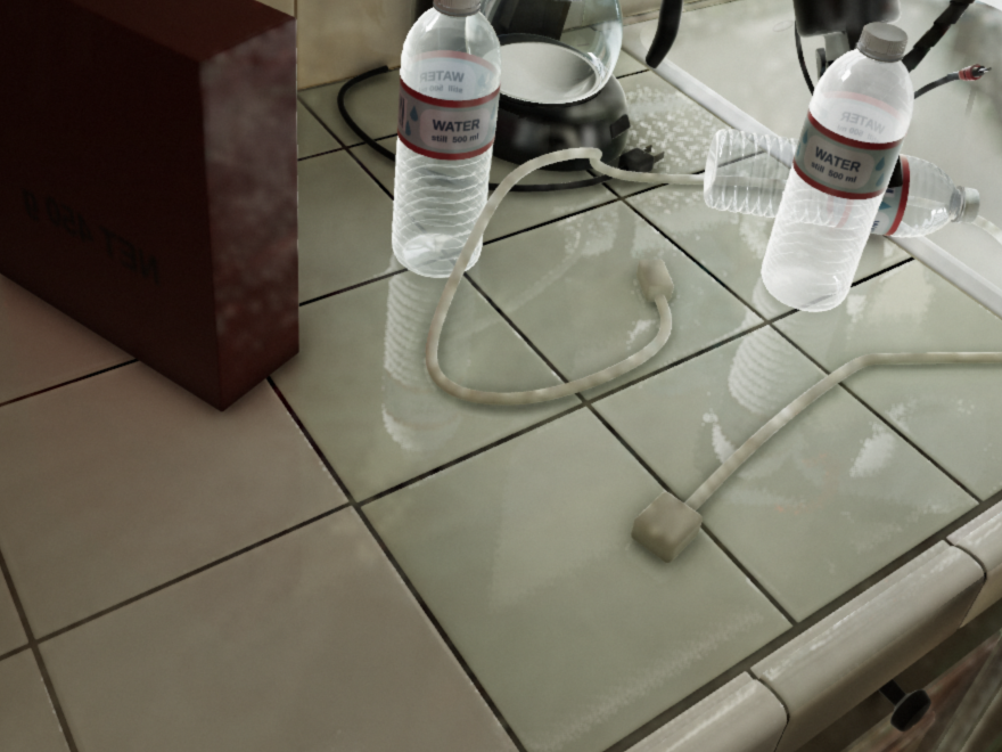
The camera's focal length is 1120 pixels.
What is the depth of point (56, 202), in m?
0.621
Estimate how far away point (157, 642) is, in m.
0.513
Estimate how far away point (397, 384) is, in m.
0.662
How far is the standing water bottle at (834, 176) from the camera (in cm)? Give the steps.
True size ≈ 6.0 cm
Edge pixels: (792, 162), (884, 193)
Size in pixels = √((884 − 792)² + (193 − 162)²) = 97 px
Distance = focal length × true size ÷ size in pixels = 1120 × 6.0 ÷ 97 = 69.3 cm
